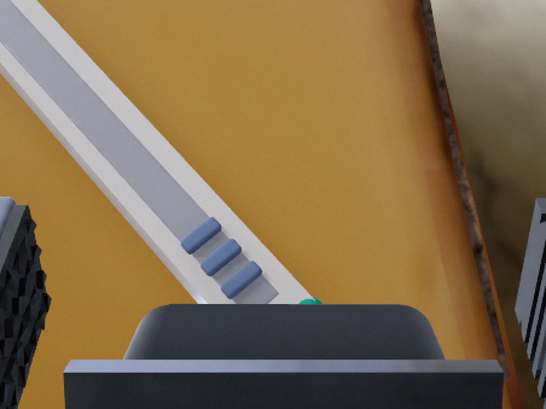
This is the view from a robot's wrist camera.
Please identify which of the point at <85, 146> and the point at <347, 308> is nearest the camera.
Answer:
point at <347, 308>
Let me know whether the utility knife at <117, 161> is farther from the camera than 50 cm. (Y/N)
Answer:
N
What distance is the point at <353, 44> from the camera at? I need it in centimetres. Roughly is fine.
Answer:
25
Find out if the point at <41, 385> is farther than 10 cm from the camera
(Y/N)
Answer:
Y
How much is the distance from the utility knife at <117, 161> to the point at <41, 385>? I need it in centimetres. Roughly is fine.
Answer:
5
